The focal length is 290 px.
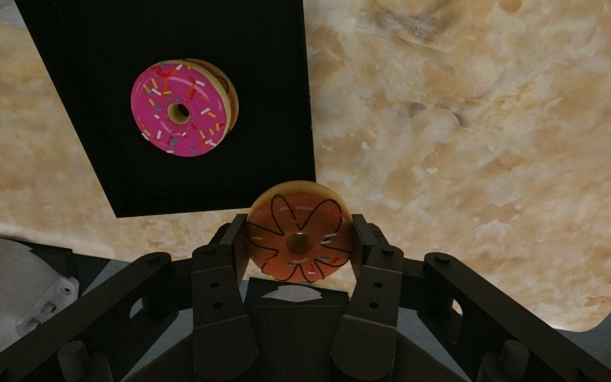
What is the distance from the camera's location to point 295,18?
18.3 centimetres

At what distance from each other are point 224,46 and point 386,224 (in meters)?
0.336

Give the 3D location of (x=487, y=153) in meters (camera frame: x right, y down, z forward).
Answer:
(0.240, -0.049, 0.386)

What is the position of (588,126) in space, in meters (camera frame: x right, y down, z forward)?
(0.357, -0.081, 0.370)

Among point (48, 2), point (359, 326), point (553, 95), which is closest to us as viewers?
point (359, 326)

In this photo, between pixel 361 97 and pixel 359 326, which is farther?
pixel 361 97

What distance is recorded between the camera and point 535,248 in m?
0.464

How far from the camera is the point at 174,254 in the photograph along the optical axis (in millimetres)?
462

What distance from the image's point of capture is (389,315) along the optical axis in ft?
0.232

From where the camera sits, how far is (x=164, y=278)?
0.102m

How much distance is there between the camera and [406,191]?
0.412m

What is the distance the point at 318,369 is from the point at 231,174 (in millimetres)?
188

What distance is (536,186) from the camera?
0.411 m

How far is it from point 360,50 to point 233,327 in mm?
330

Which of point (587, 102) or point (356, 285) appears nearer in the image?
point (356, 285)

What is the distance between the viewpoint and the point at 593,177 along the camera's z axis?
15.94 inches

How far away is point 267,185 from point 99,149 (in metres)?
0.120
